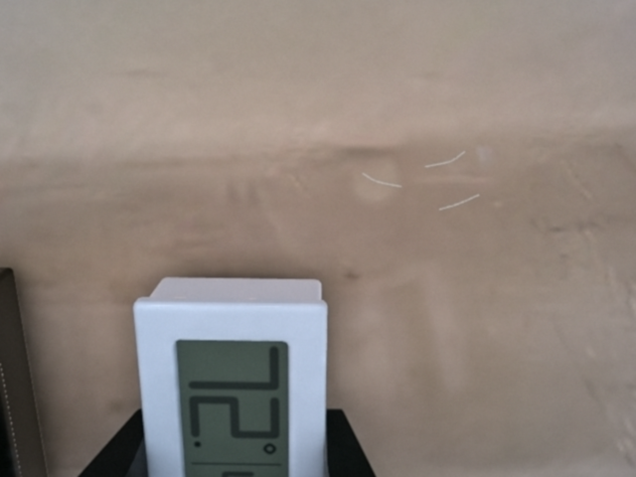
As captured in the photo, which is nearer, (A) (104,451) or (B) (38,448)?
(A) (104,451)

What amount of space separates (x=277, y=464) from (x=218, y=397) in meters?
0.018

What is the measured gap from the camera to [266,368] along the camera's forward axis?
0.332 ft

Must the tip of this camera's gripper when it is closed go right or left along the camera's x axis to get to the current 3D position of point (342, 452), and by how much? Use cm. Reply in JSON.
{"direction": "right", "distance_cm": 1.9}

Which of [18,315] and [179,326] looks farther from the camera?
[18,315]

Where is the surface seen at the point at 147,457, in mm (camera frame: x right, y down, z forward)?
(-31, 40, 105)

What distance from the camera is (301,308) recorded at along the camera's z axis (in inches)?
3.78

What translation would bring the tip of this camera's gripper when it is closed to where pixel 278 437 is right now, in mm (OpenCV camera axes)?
(8, 1, -11)

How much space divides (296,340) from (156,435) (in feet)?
0.104

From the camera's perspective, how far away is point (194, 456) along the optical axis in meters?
0.107

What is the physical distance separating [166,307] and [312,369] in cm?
2.7

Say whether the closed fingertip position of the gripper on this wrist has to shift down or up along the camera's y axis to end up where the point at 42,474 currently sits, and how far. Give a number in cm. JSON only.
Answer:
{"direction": "down", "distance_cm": 1.8}

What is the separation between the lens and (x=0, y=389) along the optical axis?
111 millimetres

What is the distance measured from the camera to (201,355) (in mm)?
101

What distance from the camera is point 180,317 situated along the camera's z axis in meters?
0.097

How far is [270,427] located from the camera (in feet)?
0.344

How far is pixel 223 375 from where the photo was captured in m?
0.102

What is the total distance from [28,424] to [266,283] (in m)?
0.064

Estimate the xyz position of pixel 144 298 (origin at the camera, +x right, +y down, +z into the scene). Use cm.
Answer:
(-2.9, 1.0, 9.7)

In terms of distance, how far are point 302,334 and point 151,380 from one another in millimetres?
28

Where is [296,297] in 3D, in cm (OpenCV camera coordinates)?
(-0.4, 1.0, 10.1)

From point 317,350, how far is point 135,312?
0.031m

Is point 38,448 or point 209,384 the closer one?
point 209,384

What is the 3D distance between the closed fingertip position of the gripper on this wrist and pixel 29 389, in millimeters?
48

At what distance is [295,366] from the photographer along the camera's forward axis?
0.326 ft
